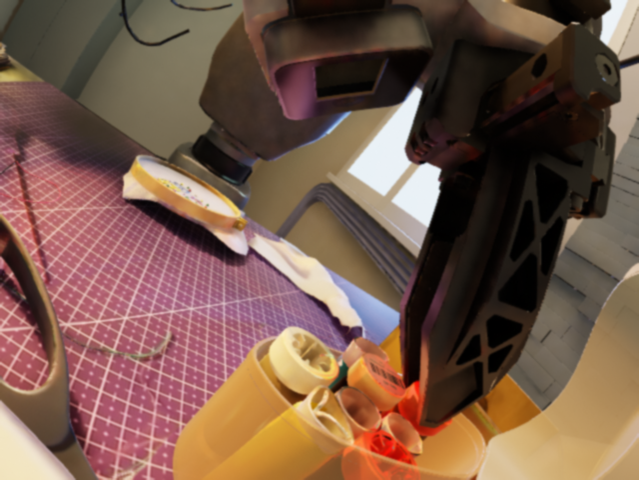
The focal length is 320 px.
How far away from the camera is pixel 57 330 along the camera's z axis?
0.069 meters

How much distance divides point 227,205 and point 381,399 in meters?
0.236

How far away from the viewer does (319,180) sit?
1.550m

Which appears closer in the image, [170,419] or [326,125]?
[170,419]

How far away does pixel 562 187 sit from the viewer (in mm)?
63

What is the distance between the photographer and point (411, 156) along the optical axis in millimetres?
99

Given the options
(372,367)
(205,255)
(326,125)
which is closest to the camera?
(372,367)

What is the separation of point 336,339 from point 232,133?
280 mm

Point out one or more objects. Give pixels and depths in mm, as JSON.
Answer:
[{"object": "embroidery hoop", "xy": [226, 221], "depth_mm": 231}]

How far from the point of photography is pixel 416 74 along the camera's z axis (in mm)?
79

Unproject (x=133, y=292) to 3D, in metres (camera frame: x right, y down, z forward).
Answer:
(-0.086, 0.024, 0.131)

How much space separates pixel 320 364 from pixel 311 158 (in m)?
1.833

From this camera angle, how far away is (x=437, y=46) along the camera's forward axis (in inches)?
3.33

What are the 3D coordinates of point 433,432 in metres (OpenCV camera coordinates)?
(0.034, 0.058, 0.081)

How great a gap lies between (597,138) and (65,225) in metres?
0.211

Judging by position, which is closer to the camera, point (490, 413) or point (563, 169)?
point (563, 169)

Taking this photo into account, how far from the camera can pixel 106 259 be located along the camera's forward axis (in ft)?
0.436

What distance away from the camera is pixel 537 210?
61 mm
